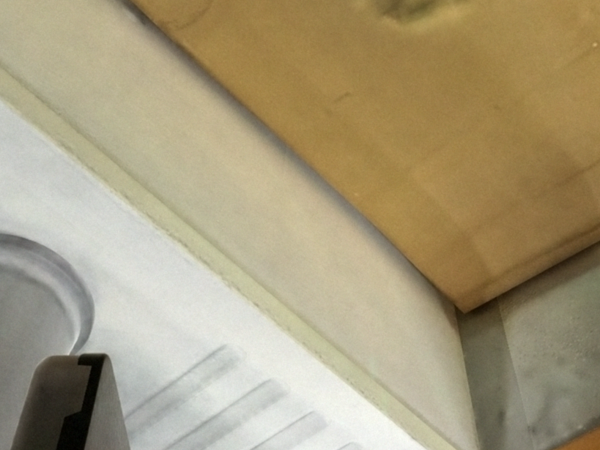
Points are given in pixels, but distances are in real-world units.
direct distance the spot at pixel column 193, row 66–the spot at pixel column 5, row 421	6.3 inches
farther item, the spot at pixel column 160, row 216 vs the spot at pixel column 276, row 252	the spot at pixel column 276, row 252
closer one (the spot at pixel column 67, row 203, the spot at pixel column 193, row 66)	the spot at pixel column 67, row 203
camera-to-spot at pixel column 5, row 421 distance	7.2 inches
